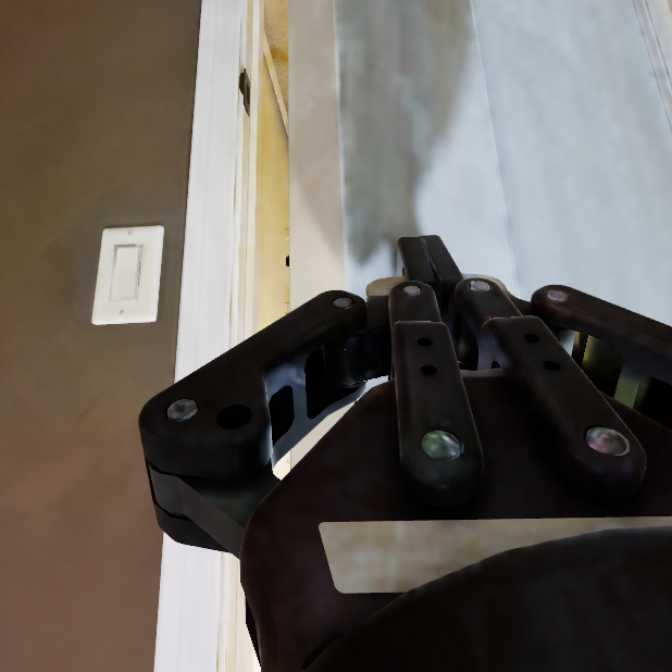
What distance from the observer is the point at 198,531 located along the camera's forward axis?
3.78 inches

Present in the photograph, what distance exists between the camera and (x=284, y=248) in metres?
1.97

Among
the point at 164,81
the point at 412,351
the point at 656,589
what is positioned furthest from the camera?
the point at 164,81

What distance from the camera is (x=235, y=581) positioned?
562 millimetres

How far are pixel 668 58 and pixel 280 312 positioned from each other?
4.778ft

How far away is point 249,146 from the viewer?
646 millimetres

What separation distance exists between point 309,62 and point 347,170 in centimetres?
6.1

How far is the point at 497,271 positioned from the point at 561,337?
0.335 ft

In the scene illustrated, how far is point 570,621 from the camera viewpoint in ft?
0.12

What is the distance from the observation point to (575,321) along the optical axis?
0.11 meters

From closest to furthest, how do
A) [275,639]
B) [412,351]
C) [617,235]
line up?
[275,639], [412,351], [617,235]

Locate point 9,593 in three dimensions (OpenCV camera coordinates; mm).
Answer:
(-318, 240, 548)

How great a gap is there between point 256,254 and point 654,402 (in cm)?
56.1

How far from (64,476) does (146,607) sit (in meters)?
0.15

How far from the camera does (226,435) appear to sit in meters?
0.08

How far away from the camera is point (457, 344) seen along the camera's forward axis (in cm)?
13.1

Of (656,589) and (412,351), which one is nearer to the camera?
(656,589)

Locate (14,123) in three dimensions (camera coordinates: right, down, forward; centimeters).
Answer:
(-43.2, -29.3, 63.7)

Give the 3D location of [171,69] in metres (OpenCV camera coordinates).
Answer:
(-0.229, -0.375, 0.636)

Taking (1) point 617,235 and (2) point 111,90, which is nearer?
(1) point 617,235

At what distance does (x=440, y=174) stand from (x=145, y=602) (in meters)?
0.52

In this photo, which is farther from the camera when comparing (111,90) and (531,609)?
(111,90)

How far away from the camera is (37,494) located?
0.56 m
